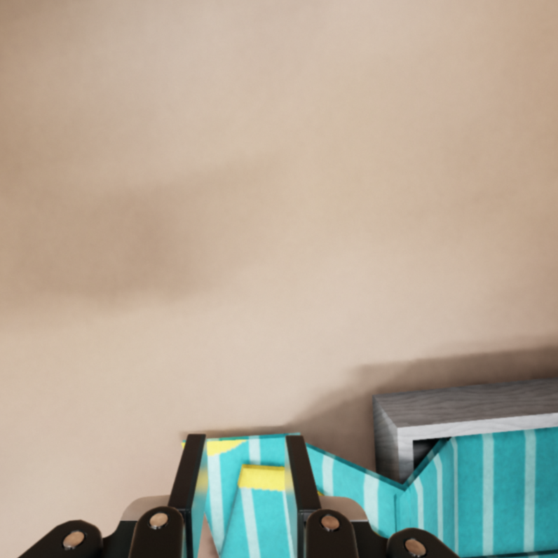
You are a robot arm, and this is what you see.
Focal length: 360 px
* **the spot at column 298, row 551 camera distance:** 10.0 cm
* **the spot at column 522, row 315 rearward offset from the spot at column 243, row 95:** 3.4 cm
* **the spot at column 375, row 106 depth estimate:** 21.3 cm
* **depth reading for the spot at column 126, row 390:** 22.2 cm
* **the spot at column 478, row 71 range from camera:** 21.6 cm
* **the spot at column 308, row 61 depth (from camera):** 20.6 cm
